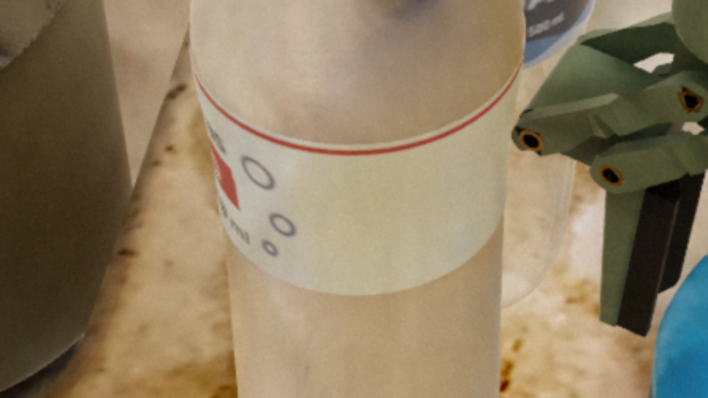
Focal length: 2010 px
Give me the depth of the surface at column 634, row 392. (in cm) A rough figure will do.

56

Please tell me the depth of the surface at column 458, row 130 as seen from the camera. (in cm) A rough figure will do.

38

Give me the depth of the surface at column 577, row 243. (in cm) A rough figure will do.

60

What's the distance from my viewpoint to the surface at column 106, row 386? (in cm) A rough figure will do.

56

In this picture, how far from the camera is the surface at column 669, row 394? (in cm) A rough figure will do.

52

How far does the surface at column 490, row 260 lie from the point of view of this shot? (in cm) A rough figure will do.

42

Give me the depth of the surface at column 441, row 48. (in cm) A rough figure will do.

37

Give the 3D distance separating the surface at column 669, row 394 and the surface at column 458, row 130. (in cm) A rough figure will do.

17

